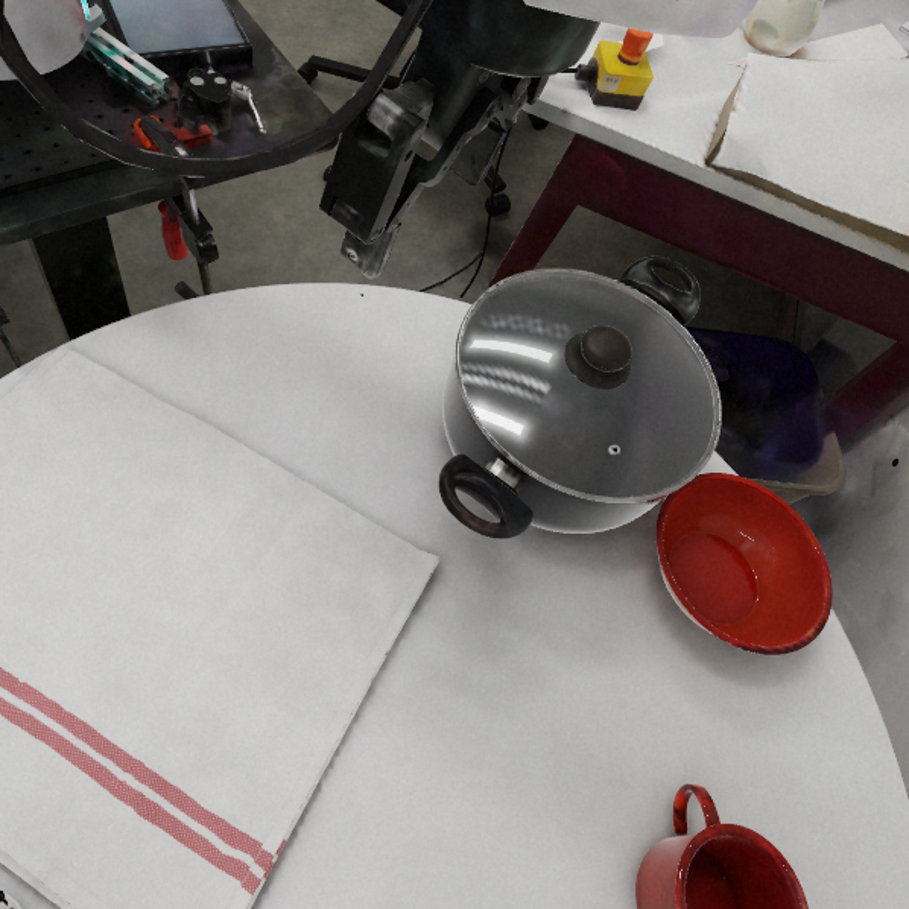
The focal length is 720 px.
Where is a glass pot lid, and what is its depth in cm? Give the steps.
Pixel: (558, 342)
Edge pixels: (462, 322), (714, 448)
Size in the image = √((714 - 462)² + (448 - 322)²) = 282 px
Actual size ≈ 24.4 cm
Distance from the camera = focal length × actual size / size in the image = 720 × 24.4 / 282 = 62.3 cm
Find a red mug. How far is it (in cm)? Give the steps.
Pixel: (716, 903)
Edge pixels: (641, 863), (788, 863)
Size in the image = 788 - 641 = 147 px
Actual size ≈ 10.2 cm
Distance from the camera = focal length × actual size / size in the image = 720 × 10.2 / 147 = 50.0 cm
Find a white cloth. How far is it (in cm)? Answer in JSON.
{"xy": [154, 585], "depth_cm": 57.8}
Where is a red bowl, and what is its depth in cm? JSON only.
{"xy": [783, 604], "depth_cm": 65.5}
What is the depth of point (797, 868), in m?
0.553
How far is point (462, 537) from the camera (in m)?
0.654
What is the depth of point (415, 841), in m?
0.517
